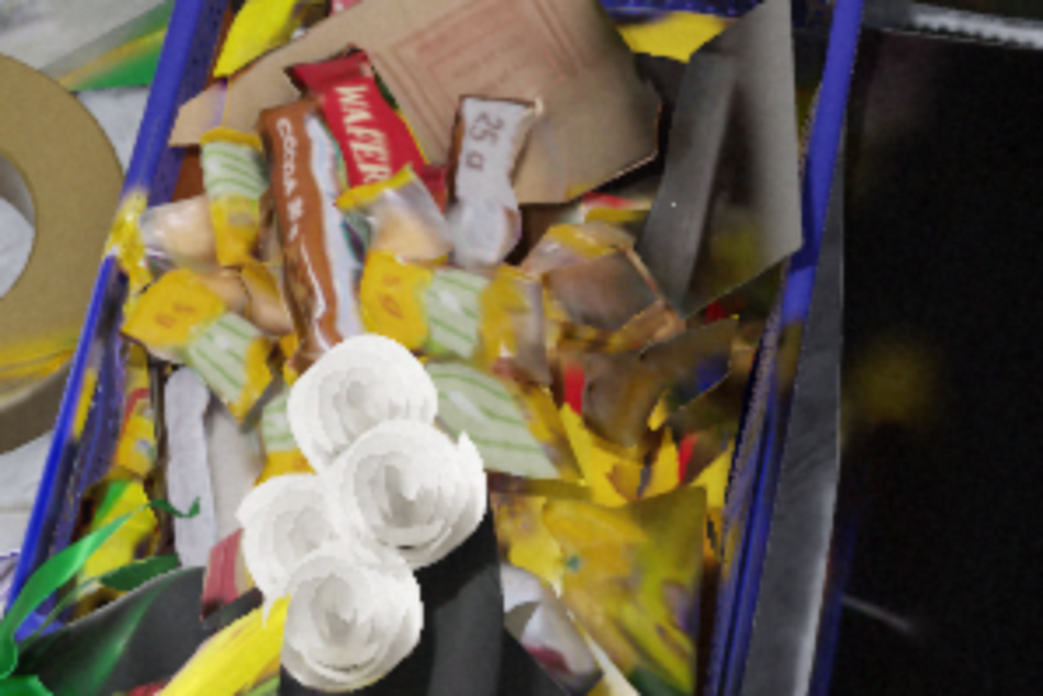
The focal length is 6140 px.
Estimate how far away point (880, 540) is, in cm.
209.7
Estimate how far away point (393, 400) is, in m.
1.884
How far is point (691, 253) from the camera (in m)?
2.104
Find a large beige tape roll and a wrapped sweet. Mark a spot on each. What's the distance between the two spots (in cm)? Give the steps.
Large beige tape roll: pixel (22, 138), depth ≈ 216.9 cm
Wrapped sweet: pixel (614, 393), depth ≈ 207.6 cm
Difference in the image plane ≈ 22.8 cm
Depth difference = 216.9 − 207.6 = 9.3 cm
Straight-line distance = √(difference in the image plane² + depth difference²) = √(22.8² + 9.3²) = 24.6 cm
